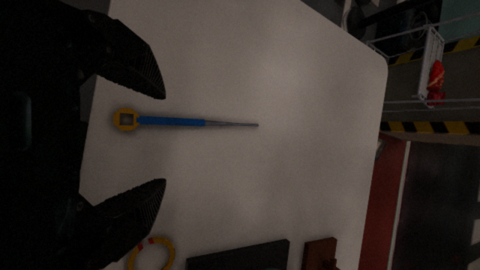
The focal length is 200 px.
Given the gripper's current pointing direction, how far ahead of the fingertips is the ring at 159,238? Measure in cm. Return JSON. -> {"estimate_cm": 5.5}
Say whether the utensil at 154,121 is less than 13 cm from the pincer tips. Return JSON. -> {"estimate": true}
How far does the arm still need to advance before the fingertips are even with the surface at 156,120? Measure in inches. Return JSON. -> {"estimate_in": 1.5}
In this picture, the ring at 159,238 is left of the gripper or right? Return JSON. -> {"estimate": "left"}
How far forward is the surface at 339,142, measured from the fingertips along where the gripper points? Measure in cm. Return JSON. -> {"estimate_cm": 26.0}
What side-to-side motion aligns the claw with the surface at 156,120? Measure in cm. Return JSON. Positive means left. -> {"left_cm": 3.1}
